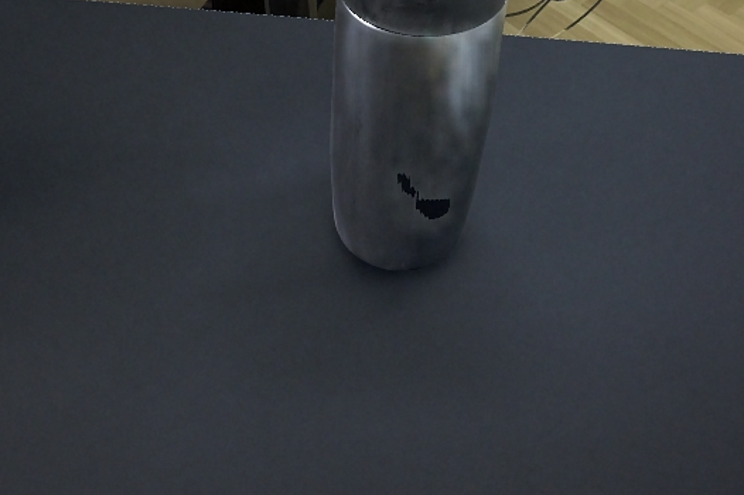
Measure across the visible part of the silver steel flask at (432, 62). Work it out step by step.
Real size: about 8.0 cm
Opposite edges: (332, 62), (498, 62)
Size in pixels = 498 - 332 = 166 px
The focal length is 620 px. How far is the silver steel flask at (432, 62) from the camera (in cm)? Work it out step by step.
Depth = focal length * real size / size in pixels = 620 * 8.0 / 166 = 29.9 cm
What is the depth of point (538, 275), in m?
0.414
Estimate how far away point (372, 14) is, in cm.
26.1
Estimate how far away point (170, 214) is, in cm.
44.0
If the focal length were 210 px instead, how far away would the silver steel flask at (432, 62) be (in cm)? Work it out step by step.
Depth = focal length * real size / size in pixels = 210 * 8.0 / 166 = 10.1 cm
